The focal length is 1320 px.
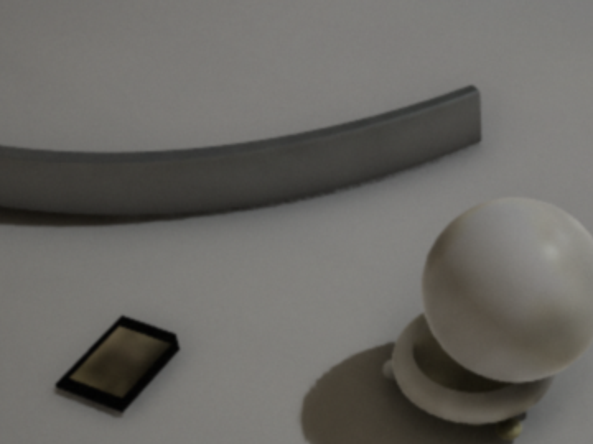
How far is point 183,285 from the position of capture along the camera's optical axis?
1.369 ft

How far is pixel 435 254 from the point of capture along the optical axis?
13.40 inches

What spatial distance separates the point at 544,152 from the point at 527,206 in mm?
121

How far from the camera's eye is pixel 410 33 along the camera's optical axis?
52.5 centimetres

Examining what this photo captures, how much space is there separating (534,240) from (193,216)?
152mm

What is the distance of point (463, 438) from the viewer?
35.4cm

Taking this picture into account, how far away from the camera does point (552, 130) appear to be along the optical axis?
46.2cm

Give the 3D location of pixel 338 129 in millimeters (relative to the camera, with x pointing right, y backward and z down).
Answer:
(14, -436, -31)

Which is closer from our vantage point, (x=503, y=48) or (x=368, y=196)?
(x=368, y=196)

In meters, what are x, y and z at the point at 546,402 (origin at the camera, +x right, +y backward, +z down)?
(0.069, -0.361, 0.050)

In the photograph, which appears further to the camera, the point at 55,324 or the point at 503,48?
the point at 503,48

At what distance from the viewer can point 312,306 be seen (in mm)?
403

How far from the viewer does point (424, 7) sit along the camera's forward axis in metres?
0.54

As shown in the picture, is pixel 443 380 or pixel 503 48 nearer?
pixel 443 380

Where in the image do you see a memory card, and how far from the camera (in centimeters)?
[116, 382], 38.2 centimeters

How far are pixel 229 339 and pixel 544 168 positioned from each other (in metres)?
0.13

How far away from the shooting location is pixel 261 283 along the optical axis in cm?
41.4

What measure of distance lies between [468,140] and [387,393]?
12.0 cm
